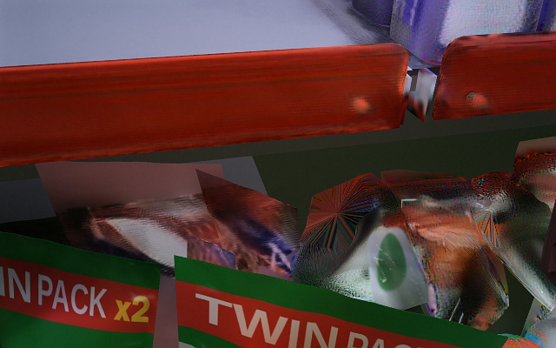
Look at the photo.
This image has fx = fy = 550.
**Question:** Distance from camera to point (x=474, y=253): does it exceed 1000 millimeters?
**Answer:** Nope

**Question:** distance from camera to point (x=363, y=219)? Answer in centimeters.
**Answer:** 49.5 centimeters

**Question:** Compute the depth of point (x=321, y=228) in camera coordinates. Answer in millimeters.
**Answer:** 479 millimeters

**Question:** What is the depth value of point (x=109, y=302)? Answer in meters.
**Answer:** 0.369 meters

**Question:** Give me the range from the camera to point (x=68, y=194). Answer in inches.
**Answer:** 16.2 inches

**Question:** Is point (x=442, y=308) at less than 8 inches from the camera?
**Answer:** Nope

